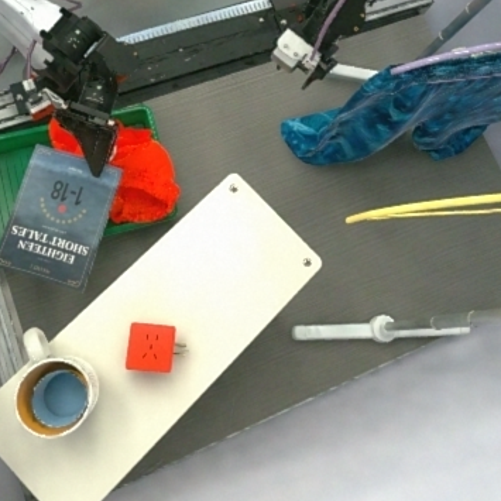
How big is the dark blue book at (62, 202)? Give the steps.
Physical size ≈ 20.8 cm
Endpoints: (37, 277), (78, 155)
Size in the image = √((78 - 37)² + (277 - 155)²) = 129 px
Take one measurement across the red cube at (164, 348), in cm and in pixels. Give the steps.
Physical size ≈ 8.3 cm
Endpoints: (128, 345), (188, 351)
Size in the image = √((188 - 128)² + (351 - 345)²) = 60 px
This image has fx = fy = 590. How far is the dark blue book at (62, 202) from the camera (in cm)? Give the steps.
Depth = focal length × physical size / size in the image = 590 × 20.8 / 129 = 95.1 cm
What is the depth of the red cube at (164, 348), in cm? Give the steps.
Depth = focal length × physical size / size in the image = 590 × 8.3 / 60 = 81.6 cm
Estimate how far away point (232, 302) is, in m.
0.873
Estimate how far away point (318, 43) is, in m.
0.828
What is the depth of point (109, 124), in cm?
98.4
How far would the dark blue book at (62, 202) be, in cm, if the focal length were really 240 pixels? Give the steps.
Depth = focal length × physical size / size in the image = 240 × 20.8 / 129 = 38.7 cm
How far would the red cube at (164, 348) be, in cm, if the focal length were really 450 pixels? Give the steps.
Depth = focal length × physical size / size in the image = 450 × 8.3 / 60 = 62.3 cm
